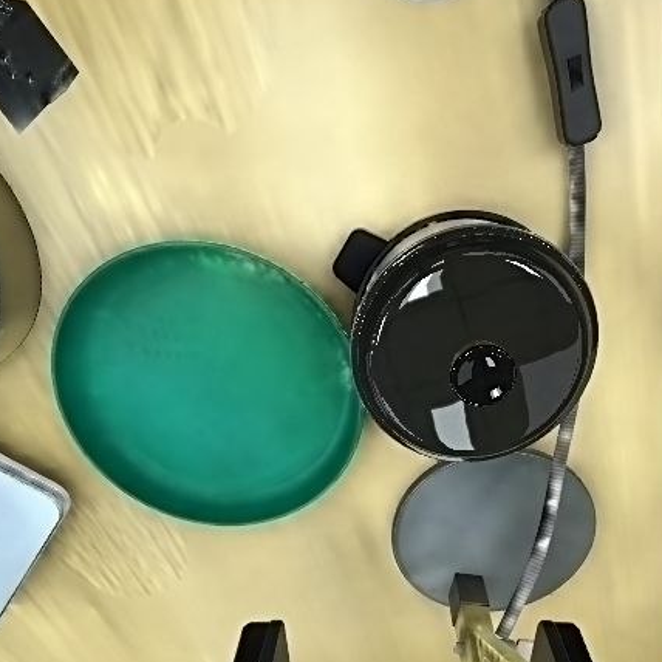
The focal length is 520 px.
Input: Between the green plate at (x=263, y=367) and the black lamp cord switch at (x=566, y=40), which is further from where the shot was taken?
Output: the green plate
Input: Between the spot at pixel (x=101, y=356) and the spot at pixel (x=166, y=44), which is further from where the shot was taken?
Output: the spot at pixel (x=101, y=356)
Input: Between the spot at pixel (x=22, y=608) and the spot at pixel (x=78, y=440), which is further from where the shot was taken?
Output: the spot at pixel (x=22, y=608)
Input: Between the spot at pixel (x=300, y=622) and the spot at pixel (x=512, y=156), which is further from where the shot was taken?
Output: the spot at pixel (x=300, y=622)
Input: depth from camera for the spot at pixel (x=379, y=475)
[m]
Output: 0.351 m
